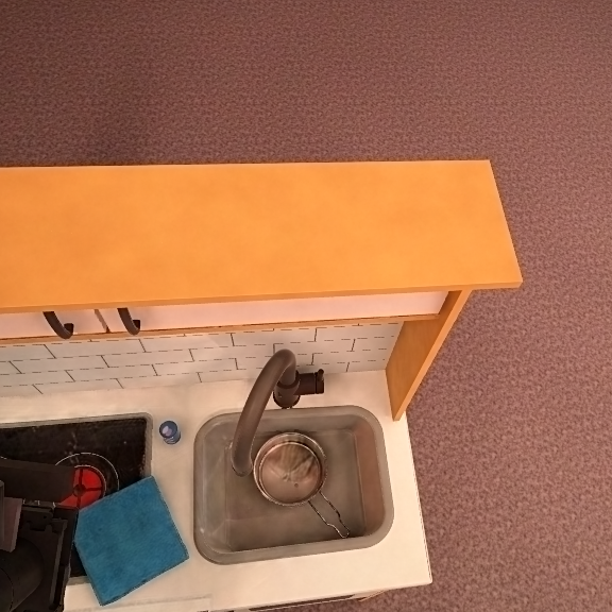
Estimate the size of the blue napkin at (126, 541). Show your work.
Real span ≈ 11.1 cm
Edges: (106, 496), (146, 583)
Span in pixels = sqrt((146 - 106)^2 + (583 - 496)^2) = 96 px
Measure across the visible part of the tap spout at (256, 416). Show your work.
Real span ≈ 14.4 cm
Edges: (232, 469), (289, 349)
Span in pixels = sqrt((289 - 232)^2 + (469 - 349)^2) = 133 px
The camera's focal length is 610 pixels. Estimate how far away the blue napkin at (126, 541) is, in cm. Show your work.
Distance from the camera = focal length * real span / span in pixels = 610 * 11.1 / 96 = 70.5 cm
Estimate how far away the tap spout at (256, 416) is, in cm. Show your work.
Distance from the camera = focal length * real span / span in pixels = 610 * 14.4 / 133 = 66.0 cm
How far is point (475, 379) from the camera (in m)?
1.58
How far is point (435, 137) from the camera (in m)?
1.96
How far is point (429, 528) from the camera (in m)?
1.39
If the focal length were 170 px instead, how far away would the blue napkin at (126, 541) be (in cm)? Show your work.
Distance from the camera = focal length * real span / span in pixels = 170 * 11.1 / 96 = 19.7 cm
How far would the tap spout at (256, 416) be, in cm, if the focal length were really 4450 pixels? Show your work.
Distance from the camera = focal length * real span / span in pixels = 4450 * 14.4 / 133 = 481.8 cm
